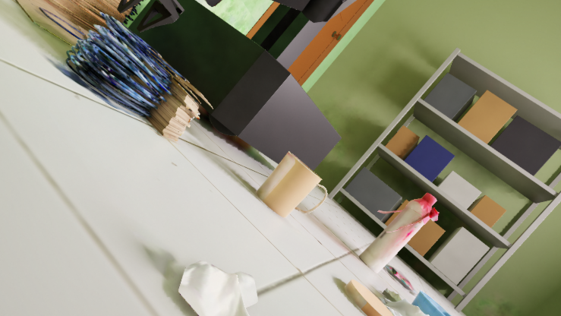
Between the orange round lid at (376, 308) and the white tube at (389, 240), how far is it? Estimated: 0.475 metres.
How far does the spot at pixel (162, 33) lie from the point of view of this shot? 1.110 metres, roughly.
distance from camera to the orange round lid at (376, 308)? The camera is 0.546 metres from the orange round lid at (376, 308).
